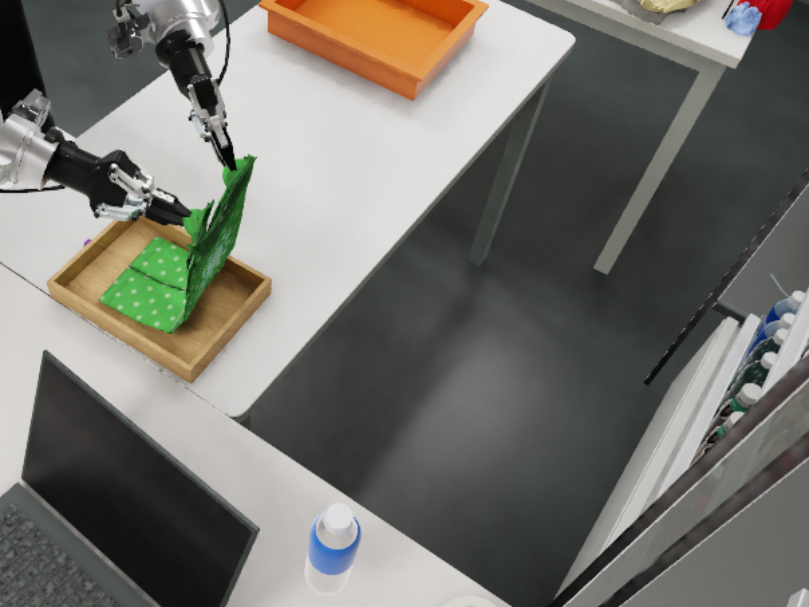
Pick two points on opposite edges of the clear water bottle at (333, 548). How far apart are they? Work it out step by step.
Actual size ≈ 5.8 cm
Endpoints: (308, 542), (355, 554)
Apparent size = √((355 - 308)² + (554 - 542)²) = 49 px
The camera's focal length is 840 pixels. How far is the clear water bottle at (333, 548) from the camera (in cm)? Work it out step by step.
Distance from the camera = focal length · actual size / apparent size = 840 · 5.8 / 49 = 99.4 cm
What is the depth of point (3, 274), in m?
1.362
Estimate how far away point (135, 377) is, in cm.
127.6
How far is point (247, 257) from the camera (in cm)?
141.8
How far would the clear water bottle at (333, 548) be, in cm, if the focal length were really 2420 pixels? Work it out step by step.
Distance from the camera = focal length · actual size / apparent size = 2420 · 5.8 / 49 = 286.4 cm
